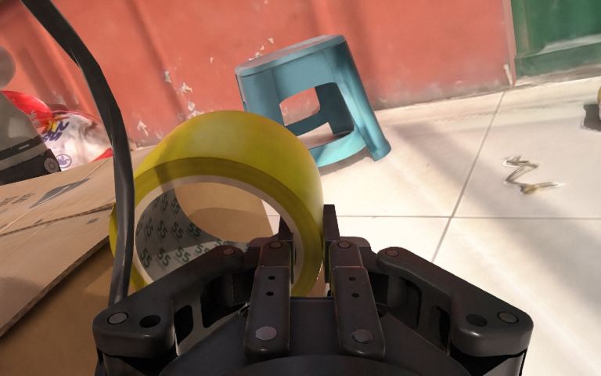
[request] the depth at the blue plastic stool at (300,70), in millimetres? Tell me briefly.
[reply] Roughly 844 mm.
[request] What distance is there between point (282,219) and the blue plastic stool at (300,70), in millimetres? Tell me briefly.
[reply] Around 704 mm, point to point.
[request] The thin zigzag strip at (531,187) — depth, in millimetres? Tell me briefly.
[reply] Approximately 620 mm.
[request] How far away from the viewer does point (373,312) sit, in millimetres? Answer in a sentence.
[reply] I'd say 119 mm.
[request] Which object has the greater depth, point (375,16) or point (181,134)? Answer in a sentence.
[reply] The more distant is point (375,16).
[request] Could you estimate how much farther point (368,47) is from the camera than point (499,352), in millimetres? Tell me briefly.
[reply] Estimated 1067 mm.
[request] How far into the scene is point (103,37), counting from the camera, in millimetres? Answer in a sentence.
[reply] I'd say 1718 mm.
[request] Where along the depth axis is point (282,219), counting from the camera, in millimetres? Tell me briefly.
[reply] Depth: 189 mm.
